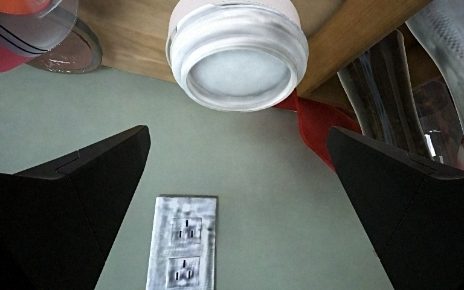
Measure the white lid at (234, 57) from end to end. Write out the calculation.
Real size ≈ 8.6 cm
Edge pixels: (169, 57), (307, 59)
Size in pixels = √((307 - 169)² + (59 - 57)²) = 138 px
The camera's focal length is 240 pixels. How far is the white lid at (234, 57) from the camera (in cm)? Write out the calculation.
Depth = focal length · real size / size in pixels = 240 · 8.6 / 138 = 15.0 cm
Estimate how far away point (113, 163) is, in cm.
8.1
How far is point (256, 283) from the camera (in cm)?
27.0
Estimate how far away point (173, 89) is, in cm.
30.7
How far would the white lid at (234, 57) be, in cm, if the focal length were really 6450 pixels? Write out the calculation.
Depth = focal length · real size / size in pixels = 6450 · 8.6 / 138 = 402.0 cm
